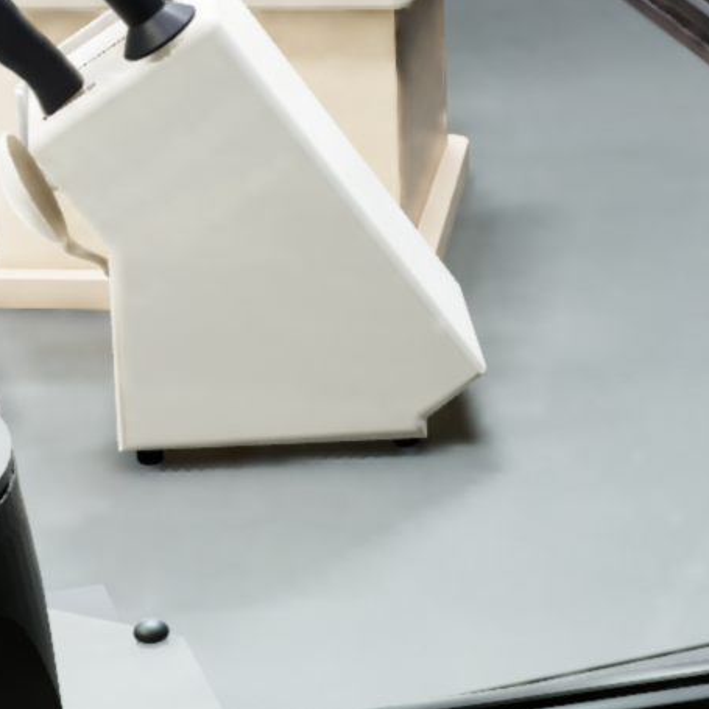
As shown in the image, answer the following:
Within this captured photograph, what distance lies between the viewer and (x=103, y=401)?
101.5 cm

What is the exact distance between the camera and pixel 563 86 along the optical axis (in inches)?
50.94

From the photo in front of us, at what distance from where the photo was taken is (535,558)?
899 millimetres

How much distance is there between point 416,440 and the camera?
971 mm

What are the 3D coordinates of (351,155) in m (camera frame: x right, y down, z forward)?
(-0.001, -0.059, 0.989)

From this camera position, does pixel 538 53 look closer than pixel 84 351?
No

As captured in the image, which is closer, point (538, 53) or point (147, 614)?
point (147, 614)

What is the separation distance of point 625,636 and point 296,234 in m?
0.162

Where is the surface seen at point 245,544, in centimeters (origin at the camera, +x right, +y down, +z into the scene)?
(-3.0, 5.2, 91.4)

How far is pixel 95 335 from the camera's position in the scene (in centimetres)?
106.7

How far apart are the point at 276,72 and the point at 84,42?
0.197 feet

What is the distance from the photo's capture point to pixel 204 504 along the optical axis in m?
0.941

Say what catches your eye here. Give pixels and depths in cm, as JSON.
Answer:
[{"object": "toy spoon", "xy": [30, 179], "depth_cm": 95.6}, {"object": "slanted block", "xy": [228, 340], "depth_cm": 94.9}]

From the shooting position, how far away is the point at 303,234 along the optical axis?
94.0 centimetres

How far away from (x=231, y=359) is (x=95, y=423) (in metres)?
0.067

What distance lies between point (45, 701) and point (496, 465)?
302 mm

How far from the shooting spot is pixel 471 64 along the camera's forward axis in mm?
1326

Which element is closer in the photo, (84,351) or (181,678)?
(181,678)
